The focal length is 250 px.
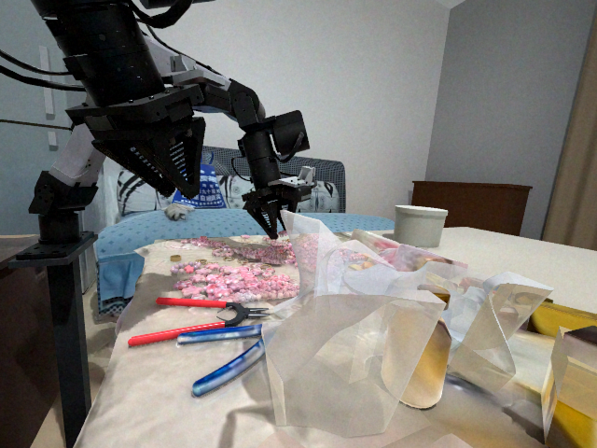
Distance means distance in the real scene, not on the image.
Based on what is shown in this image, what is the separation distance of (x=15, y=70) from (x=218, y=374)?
65.79 inches

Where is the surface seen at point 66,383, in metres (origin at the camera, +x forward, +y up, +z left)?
(0.570, -0.367, 0.536)

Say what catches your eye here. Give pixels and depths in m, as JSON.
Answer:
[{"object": "red handled pliers", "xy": [171, 335], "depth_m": 0.258}, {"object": "translucent plastic bag", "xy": [344, 336], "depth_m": 0.150}, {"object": "blue handled cutters", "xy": [245, 362], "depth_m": 0.225}, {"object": "white round container", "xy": [412, 225], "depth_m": 0.760}]

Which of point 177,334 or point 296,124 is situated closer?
point 177,334

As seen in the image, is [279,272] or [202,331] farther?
[279,272]

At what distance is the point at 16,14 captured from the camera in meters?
1.057

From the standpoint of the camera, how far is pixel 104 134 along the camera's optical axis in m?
0.208

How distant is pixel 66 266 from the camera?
532mm

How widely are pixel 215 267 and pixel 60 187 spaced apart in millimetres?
347

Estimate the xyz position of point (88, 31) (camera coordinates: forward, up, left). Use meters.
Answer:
(0.165, 0.129, 0.141)

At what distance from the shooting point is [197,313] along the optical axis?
31.5 cm

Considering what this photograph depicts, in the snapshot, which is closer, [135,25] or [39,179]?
[135,25]

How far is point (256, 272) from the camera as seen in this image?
0.445 m

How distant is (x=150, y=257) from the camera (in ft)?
1.681

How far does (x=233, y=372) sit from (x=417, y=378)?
0.152m

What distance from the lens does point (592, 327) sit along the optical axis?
182 millimetres

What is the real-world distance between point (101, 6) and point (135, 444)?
11.35 inches

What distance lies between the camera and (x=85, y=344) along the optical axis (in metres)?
0.602
